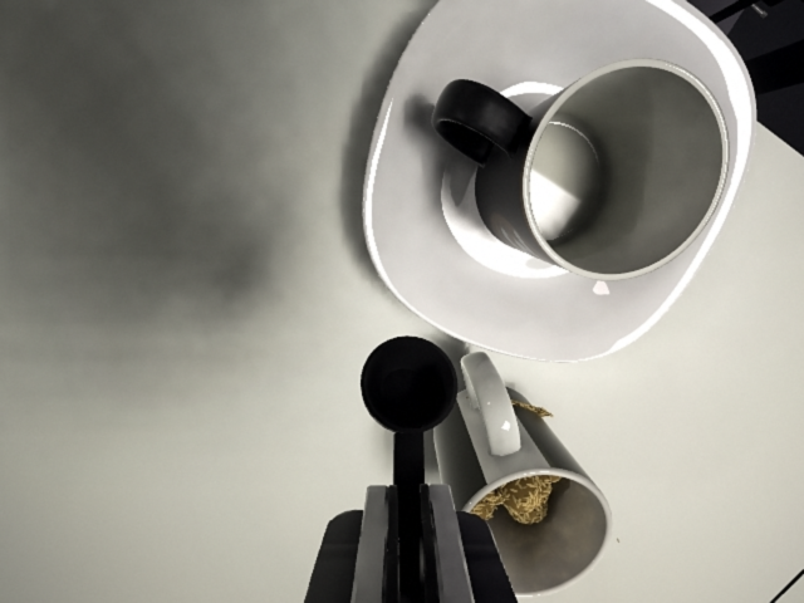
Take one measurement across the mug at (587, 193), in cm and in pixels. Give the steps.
Physical size ≈ 8.3 cm
Edge pixels: (574, 81), (598, 279)
Apparent size = sqrt((598 - 574)^2 + (279 - 81)^2) = 199 px
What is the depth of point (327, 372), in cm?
27.5
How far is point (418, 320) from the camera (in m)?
0.27
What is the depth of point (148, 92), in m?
0.22
